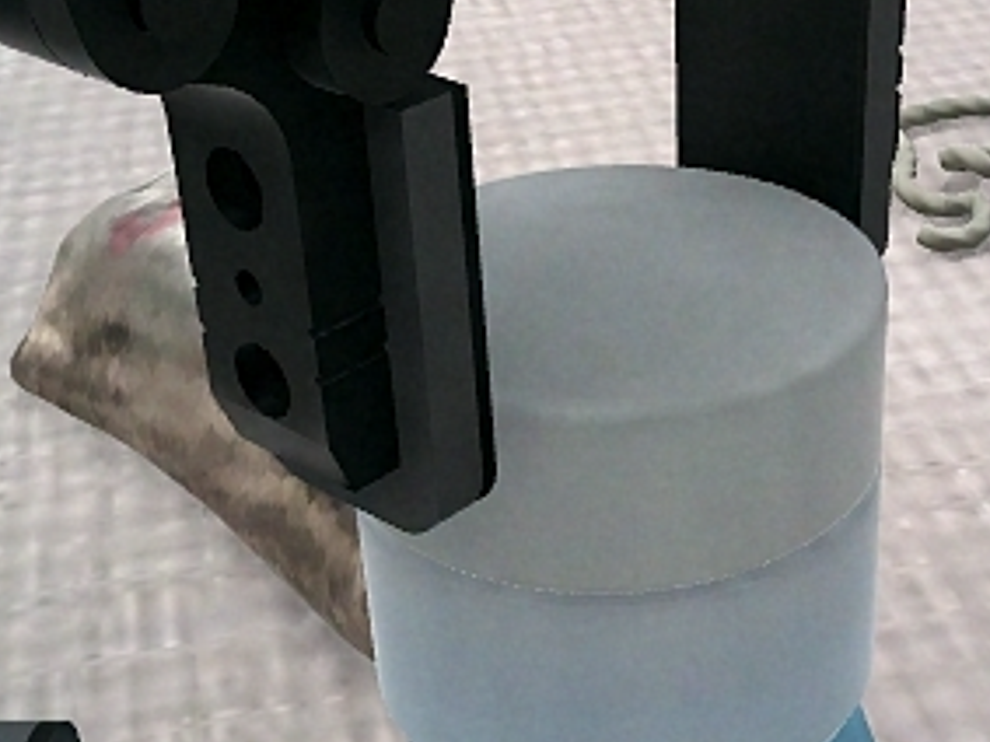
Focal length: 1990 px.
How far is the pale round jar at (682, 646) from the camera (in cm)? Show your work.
True span ≈ 4.7 cm
Edge pixels: (378, 673), (874, 630)
Apparent span = sqrt((874 - 378)^2 + (673 - 630)^2) = 498 px
Depth = focal length * true span / apparent span = 1990 * 4.7 / 498 = 18.8 cm
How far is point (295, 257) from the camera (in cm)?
14.4
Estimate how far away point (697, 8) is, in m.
0.193
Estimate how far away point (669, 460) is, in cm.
16.2
